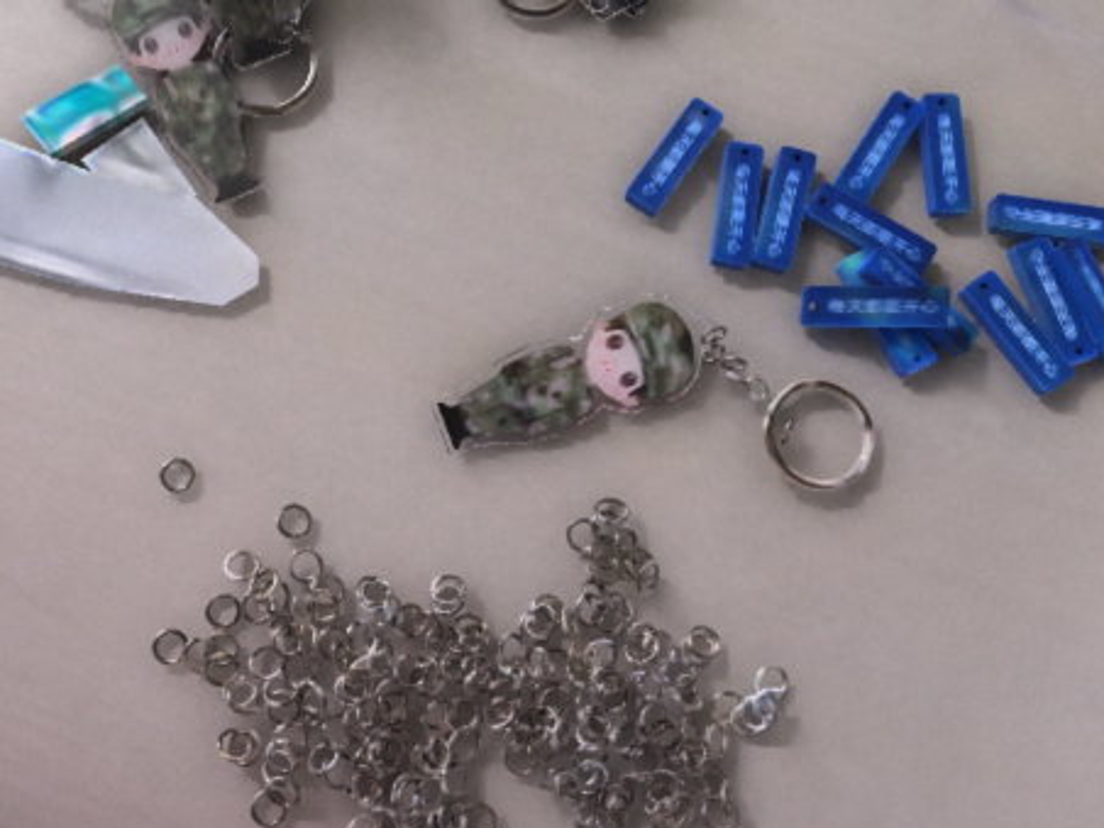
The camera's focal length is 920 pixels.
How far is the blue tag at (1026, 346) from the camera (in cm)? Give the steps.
Real size: about 2.9 cm
Edges: (973, 280), (1057, 385)
Size in the image = sqrt((1057 - 973)^2 + (385 - 280)^2) = 134 px
Depth = focal length * real size / size in the image = 920 * 2.9 / 134 = 19.9 cm
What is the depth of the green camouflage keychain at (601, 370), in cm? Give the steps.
Real size: about 5.7 cm
Edges: (449, 438), (689, 332)
Size in the image = sqrt((689 - 449)^2 + (438 - 332)^2) = 262 px
Depth = focal length * real size / size in the image = 920 * 5.7 / 262 = 20.0 cm
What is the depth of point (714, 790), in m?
0.189
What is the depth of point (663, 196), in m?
0.207
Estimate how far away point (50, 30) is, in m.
0.215
